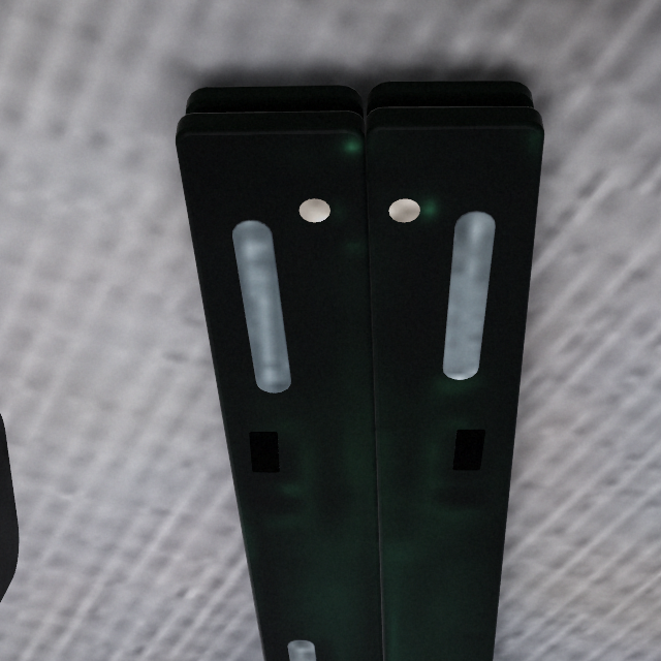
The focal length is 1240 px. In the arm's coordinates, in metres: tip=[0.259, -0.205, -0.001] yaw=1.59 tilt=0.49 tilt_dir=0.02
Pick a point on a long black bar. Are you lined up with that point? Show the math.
Long black bar: at (344, 228)
Going straight down, the gripper lands at: (349, 50)
Gap right in the image ≈ -0.001 m
Gap up in the image ≈ -0.025 m
Image right, in the arm's axes = (cos(yaw), sin(yaw)) = (cos(1.59), sin(1.59)) = (-0.019, 1.000)
Image up, in the arm's axes = (-sin(yaw), cos(yaw)) = (-1.000, -0.019)
Move = gap right · image right + gap up · image up = -0.001 · (-0.019, 1.000) + (-0.025) · (-1.000, -0.019) = (0.025, -0.001) m
Target = tip + move = (0.259, -0.205) + (0.025, -0.001) = (0.284, -0.206) m
Length of the move = √(0.025² + (-0.001)²) = 0.025 m
Lined up (within 0.02 m)? 0.025 ≥ 0.02, so no
